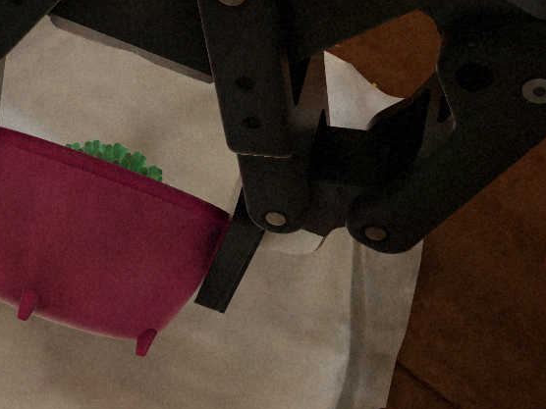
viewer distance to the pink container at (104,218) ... 20.4 centimetres
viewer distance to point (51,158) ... 20.5 centimetres
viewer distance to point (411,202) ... 19.3 centimetres
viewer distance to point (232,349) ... 28.8 centimetres
